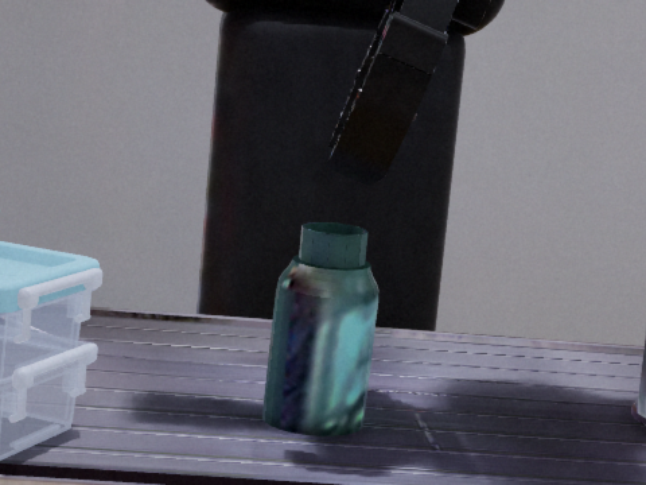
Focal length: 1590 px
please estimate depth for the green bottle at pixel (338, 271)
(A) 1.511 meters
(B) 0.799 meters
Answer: B
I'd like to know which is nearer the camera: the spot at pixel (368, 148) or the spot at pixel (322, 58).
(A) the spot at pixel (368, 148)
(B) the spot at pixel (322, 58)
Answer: A
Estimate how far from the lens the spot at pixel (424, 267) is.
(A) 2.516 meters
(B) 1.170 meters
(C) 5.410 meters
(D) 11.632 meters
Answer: B
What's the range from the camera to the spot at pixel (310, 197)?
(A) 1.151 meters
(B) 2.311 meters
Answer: A
